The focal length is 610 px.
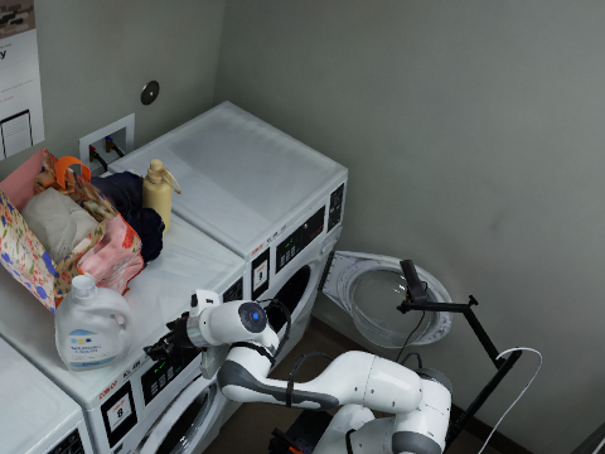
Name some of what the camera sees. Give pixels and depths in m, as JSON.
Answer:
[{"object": "white laundry detergent jug", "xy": [100, 341], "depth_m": 1.515}]

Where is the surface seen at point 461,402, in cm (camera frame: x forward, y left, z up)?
(297.8, -76.3, -84.3)

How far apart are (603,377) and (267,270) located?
1428 mm

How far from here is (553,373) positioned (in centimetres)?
261.1

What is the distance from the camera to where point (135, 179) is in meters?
1.96

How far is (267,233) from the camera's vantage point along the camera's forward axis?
82.82 inches

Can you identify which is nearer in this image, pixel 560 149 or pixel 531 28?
pixel 531 28

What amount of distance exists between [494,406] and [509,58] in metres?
1.63

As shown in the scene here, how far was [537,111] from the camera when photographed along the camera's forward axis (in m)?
2.10

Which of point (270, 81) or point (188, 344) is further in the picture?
point (270, 81)

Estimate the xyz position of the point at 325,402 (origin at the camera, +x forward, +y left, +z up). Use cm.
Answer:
(125.5, -4.7, -35.8)

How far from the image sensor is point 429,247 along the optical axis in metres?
2.62

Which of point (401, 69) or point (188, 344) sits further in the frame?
point (401, 69)

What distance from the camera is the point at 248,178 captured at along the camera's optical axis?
2.31m

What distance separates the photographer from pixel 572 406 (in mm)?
2646

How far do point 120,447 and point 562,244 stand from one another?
167.5 centimetres

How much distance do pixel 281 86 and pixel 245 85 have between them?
19.3 centimetres

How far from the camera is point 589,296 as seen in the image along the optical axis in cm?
234.7
